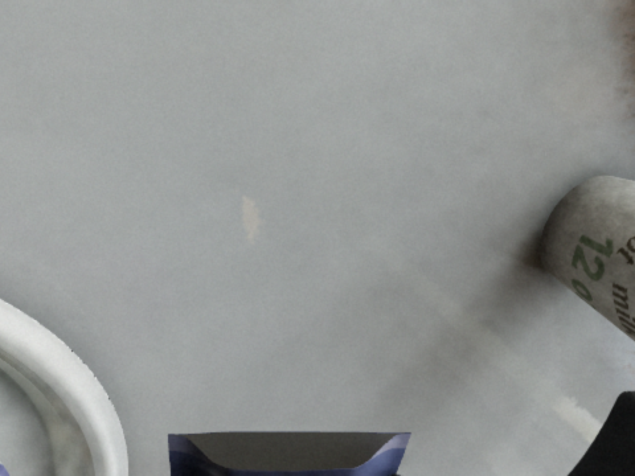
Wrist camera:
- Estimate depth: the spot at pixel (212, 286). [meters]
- 0.210m
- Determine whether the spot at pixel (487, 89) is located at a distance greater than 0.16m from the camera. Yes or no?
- Yes
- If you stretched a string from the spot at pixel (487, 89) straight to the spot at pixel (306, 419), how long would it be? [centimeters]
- 18.0cm
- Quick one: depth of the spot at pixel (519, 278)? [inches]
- 10.8in
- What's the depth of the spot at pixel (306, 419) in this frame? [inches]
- 10.2in
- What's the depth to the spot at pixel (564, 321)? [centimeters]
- 30.2cm
